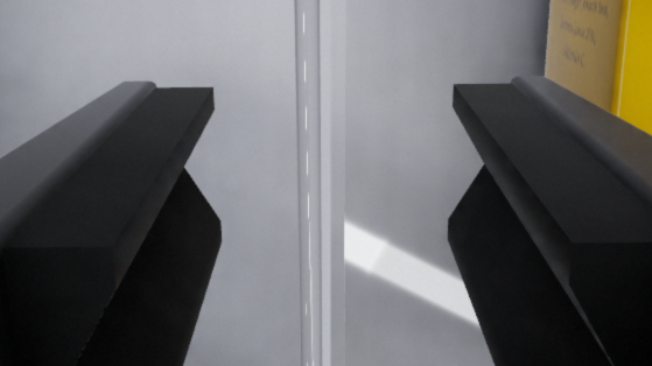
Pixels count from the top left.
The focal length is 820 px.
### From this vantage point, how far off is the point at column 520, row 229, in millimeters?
88 mm.

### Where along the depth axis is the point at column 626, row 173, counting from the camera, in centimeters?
6.7 cm.

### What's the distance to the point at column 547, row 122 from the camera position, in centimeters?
8.6 cm.

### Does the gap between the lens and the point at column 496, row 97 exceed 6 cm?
Yes.

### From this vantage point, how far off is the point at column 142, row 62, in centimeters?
17.1 cm.

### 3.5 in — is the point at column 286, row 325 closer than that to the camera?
No.

